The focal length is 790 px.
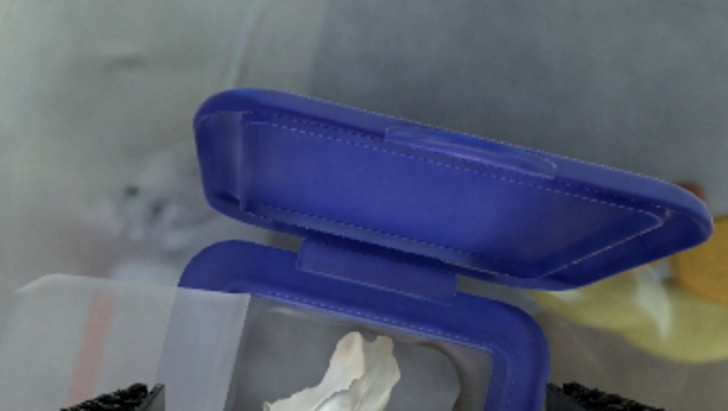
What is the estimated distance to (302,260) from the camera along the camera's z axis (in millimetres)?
151

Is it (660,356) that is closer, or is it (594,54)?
(594,54)

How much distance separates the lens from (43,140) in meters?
0.139

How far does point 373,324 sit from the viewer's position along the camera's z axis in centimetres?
15.5

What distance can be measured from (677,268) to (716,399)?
0.028 metres

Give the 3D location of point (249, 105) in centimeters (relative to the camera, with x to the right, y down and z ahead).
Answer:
(-1.4, -1.2, 9.4)

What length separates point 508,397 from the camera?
0.508 feet

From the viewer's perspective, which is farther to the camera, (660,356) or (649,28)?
(660,356)

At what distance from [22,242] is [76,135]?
0.023 meters

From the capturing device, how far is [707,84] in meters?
0.134

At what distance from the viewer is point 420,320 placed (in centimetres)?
15.3

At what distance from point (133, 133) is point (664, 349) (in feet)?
0.341

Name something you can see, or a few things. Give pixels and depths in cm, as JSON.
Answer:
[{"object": "white wipe", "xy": [337, 397], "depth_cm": 15.5}]

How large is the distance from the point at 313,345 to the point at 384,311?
0.054 feet

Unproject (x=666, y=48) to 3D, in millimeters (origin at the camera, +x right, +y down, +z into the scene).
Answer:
(49, -26, 133)

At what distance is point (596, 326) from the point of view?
6.18 inches

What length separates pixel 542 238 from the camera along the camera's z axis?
0.133 metres
